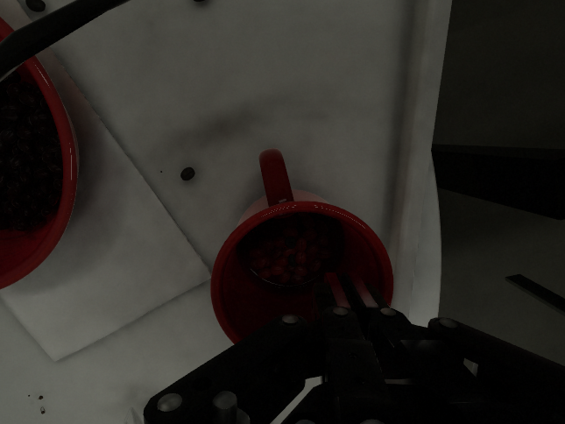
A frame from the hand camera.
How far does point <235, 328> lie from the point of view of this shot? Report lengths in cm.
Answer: 16.8 centimetres
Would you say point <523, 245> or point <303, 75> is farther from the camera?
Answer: Point <523, 245>
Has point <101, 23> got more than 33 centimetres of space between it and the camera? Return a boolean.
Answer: False
